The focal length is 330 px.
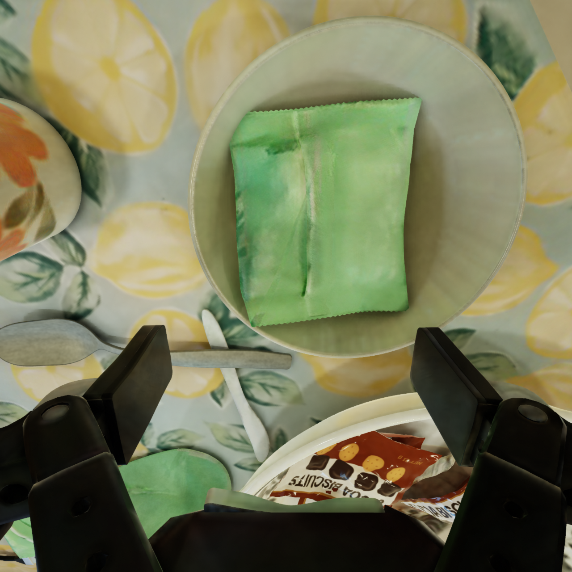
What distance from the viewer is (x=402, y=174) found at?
0.16 meters

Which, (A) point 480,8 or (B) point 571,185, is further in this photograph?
(B) point 571,185

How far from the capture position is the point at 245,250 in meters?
0.15

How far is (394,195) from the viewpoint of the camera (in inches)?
6.42

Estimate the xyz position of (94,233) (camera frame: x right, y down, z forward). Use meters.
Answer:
(-0.123, -0.034, 0.216)

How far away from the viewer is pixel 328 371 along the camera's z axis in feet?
0.85

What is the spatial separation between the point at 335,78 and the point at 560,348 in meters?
0.25

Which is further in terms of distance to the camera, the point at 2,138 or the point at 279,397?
the point at 279,397

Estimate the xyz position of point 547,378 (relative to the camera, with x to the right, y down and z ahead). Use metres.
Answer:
(0.202, 0.072, 0.259)

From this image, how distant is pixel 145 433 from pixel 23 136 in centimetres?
23.5

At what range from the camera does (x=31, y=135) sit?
169mm

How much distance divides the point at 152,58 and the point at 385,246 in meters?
0.16

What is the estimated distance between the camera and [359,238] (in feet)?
0.53

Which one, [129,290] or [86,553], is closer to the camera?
[86,553]

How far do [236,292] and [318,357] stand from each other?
0.358 ft

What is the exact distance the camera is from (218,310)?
0.781 feet

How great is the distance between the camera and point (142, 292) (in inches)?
9.16
